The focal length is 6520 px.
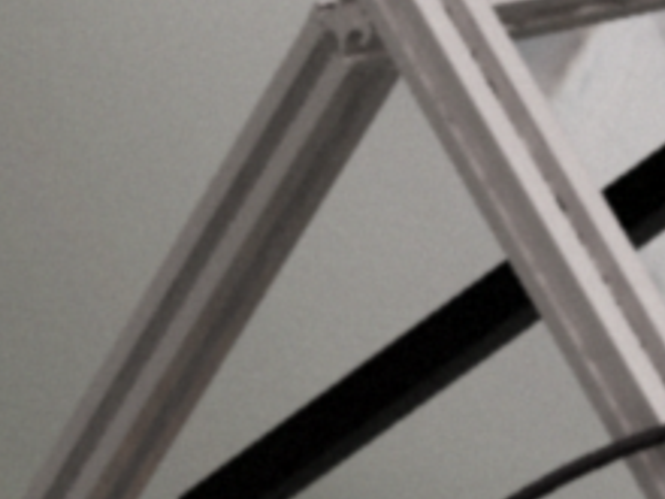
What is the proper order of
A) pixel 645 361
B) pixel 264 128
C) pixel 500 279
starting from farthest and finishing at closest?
1. pixel 500 279
2. pixel 264 128
3. pixel 645 361

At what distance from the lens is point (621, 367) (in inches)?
60.55

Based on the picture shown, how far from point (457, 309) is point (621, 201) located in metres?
0.07

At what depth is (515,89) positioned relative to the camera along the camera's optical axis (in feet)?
5.17

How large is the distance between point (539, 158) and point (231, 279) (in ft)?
0.44

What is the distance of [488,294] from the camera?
2369mm

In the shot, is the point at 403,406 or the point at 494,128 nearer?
the point at 494,128

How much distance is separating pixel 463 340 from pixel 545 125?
2.627 ft

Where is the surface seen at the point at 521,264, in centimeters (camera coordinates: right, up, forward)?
(4.5, -0.4, 156.4)

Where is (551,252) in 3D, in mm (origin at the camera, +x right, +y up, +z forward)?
(52, -1, 1553)

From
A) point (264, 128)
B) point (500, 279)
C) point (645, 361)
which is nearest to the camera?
point (645, 361)

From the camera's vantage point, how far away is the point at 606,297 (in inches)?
60.86

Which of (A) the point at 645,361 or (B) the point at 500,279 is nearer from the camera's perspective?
(A) the point at 645,361

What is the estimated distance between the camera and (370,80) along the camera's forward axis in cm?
162.9

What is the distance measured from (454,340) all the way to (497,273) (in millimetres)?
29

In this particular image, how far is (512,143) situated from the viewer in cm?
156.4

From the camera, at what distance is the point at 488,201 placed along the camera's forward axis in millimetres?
1570

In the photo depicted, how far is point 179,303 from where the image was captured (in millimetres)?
1706

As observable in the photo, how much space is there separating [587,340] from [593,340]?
10mm

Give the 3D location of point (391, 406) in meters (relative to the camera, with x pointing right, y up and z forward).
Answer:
(0.021, -0.057, 2.381)

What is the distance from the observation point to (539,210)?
1.55 meters

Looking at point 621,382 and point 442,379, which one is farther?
point 442,379

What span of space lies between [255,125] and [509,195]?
108 millimetres
